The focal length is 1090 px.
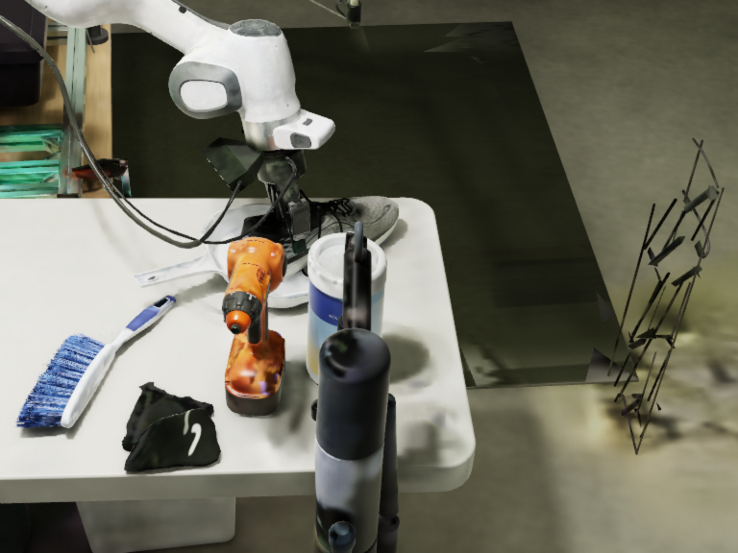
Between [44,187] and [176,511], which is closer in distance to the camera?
[44,187]

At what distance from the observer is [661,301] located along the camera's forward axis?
306.2 cm

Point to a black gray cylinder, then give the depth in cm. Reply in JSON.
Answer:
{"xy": [351, 449], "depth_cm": 125.7}

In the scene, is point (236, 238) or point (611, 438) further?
point (611, 438)

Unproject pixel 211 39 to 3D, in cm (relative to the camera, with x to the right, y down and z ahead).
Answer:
(-23.1, -34.8, 159.6)

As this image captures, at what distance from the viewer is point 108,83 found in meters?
2.412

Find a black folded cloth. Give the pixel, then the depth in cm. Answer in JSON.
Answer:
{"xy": [196, 427], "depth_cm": 147.1}

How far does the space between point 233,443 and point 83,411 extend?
8.60 inches

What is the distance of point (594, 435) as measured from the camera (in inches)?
105.37

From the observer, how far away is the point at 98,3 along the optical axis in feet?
5.010

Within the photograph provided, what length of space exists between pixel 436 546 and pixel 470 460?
38.46 inches

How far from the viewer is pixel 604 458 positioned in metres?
2.623

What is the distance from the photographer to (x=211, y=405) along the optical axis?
5.017 feet

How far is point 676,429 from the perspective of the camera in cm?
270.4

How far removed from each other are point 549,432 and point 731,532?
476 millimetres

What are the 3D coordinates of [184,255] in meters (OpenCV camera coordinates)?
(-0.301, -0.034, 1.777)

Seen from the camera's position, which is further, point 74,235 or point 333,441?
point 74,235

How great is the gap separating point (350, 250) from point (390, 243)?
524mm

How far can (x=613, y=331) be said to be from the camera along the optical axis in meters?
2.947
